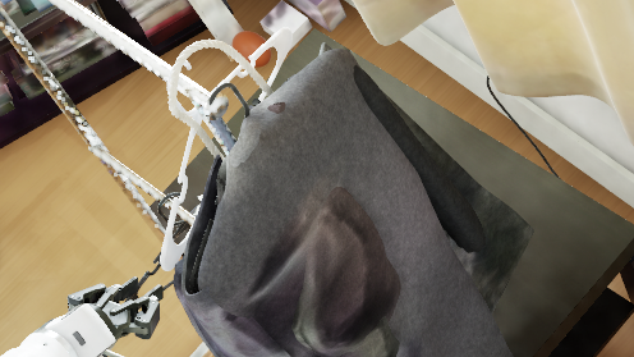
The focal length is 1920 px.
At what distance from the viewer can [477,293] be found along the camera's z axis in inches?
129.99

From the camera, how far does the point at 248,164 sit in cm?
261.6

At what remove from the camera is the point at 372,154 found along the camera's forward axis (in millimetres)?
2871

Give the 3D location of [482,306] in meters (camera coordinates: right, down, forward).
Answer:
(0.286, 0.221, 3.328)

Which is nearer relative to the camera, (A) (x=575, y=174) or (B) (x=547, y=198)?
(B) (x=547, y=198)

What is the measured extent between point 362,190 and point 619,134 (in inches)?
48.54

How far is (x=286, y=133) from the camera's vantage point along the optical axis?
2.672m

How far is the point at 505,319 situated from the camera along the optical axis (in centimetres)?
365.7

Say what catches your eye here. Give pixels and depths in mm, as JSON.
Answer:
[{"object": "dark grey garment", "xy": [272, 280], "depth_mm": 2762}, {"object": "clothes rack", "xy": [123, 179], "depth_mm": 3733}]

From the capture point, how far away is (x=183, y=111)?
8.791 ft

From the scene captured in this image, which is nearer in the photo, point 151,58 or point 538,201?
point 151,58

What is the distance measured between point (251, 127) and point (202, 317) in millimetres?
290

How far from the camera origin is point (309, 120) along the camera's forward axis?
2.707 metres

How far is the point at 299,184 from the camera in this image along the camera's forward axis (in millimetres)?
2718

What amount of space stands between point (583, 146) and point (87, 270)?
4.056 ft

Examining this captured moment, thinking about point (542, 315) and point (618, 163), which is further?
point (618, 163)

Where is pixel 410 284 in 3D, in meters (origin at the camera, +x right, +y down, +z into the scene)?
(0.150, 0.169, 3.073)

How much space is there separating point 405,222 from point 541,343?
0.717 m
